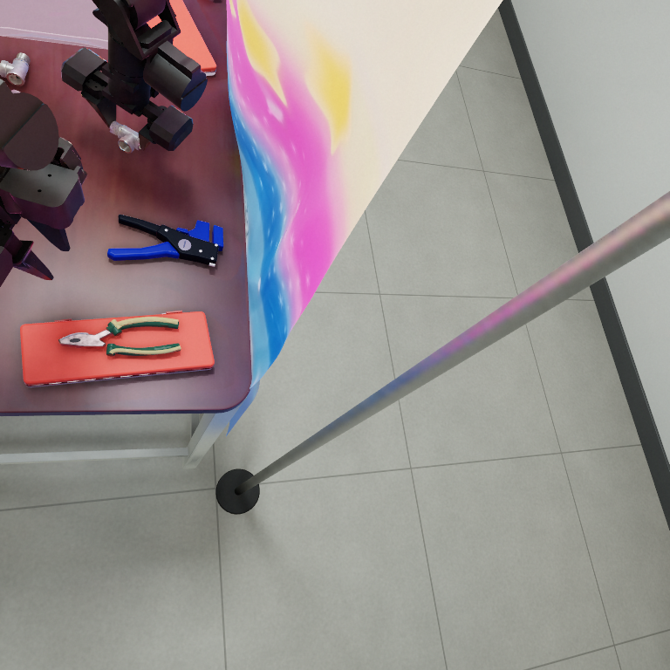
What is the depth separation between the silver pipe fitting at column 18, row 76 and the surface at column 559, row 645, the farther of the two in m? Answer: 0.77 m
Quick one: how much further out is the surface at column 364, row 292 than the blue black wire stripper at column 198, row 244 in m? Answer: 1.00 m
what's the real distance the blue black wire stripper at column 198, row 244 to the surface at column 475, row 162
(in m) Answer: 1.76 m
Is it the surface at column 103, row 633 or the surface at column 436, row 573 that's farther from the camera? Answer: The surface at column 436, row 573
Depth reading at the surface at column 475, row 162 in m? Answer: 2.30 m
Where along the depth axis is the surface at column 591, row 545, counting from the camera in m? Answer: 1.79 m
